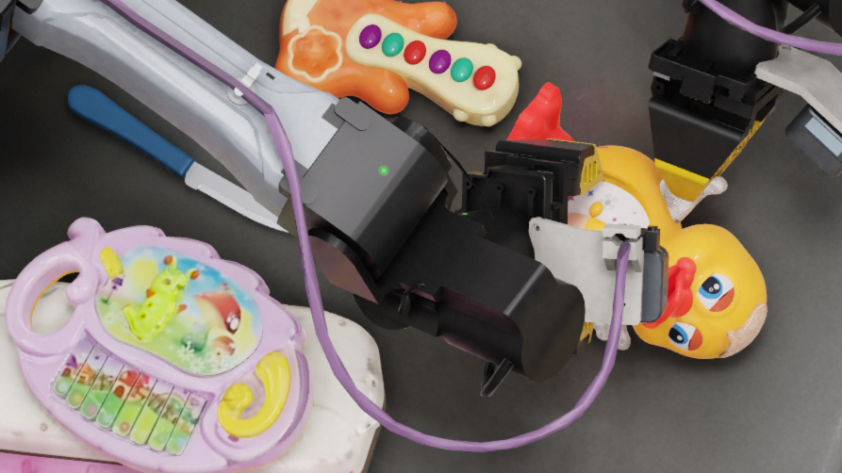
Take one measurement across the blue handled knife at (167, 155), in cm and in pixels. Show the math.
Actual size: about 17.0 cm
Edge pixels: (69, 91), (278, 229)
Size in the image = sqrt((278 - 69)^2 + (229 - 91)^2) = 250 px
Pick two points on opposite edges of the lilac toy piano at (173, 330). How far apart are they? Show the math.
Actual size: about 14.0 cm
Edge pixels: (100, 453), (218, 256)
Size in the image = sqrt((218 - 100)^2 + (453 - 256)^2) = 230 px
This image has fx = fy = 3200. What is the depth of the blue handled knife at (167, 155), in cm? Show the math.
Distance from the camera = focal length * actual size / size in the image = 3200 * 17.0 / 250 = 217.6 cm
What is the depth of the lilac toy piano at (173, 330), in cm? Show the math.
Distance from the camera = focal length * actual size / size in the image = 3200 * 14.0 / 230 = 194.8 cm
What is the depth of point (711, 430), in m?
1.963
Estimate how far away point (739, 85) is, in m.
1.865
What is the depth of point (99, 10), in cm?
170.6
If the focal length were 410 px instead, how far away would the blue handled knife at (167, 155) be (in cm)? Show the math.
Distance from the camera = focal length * actual size / size in the image = 410 * 17.0 / 250 = 27.9 cm
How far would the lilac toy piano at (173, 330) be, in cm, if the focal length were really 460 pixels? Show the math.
Distance from the camera = focal length * actual size / size in the image = 460 * 14.0 / 230 = 28.0 cm
